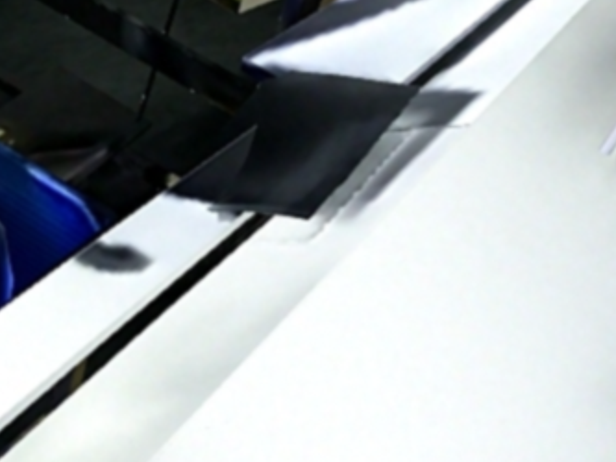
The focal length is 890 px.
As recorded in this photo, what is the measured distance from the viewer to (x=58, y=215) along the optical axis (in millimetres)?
937

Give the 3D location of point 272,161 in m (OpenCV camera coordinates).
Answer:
(-0.038, -0.071, 0.933)

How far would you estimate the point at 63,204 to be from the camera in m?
0.925

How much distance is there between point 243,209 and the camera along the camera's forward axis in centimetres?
85.1

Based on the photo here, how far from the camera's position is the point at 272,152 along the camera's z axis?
3.121ft

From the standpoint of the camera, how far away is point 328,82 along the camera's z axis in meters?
1.066

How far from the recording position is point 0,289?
851 mm

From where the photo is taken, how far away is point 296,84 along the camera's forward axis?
107.1cm

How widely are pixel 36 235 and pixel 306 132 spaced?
31.7 centimetres

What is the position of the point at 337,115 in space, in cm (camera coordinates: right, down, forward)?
(2.9, -12.3, 99.1)

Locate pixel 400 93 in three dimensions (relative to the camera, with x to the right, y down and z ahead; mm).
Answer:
(97, -149, 1024)

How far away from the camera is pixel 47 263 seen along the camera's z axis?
0.979m

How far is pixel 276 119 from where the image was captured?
101.0cm
